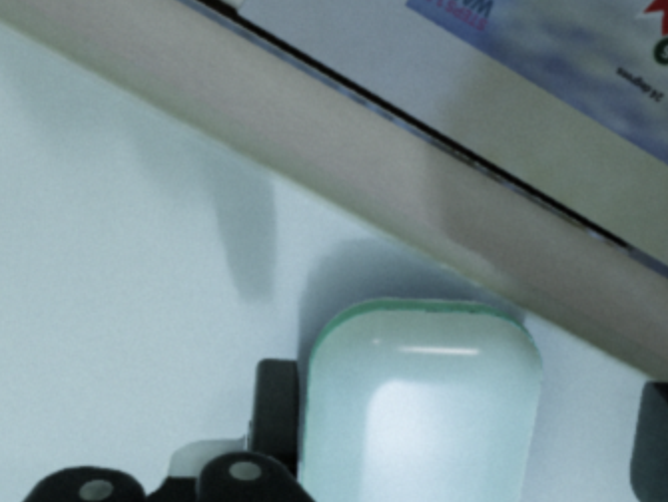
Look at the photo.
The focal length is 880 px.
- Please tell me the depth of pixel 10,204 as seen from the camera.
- Somewhere near 16.9 centimeters.
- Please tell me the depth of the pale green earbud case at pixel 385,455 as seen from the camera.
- Somewhere near 17.1 centimeters.
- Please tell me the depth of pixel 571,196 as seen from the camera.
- Somewhere near 35.6 centimeters.
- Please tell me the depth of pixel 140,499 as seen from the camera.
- Somewhere near 10.8 centimeters.
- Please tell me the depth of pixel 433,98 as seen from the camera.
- Somewhere near 33.5 centimeters.
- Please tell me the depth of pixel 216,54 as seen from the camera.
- Somewhere near 28.3 centimeters.
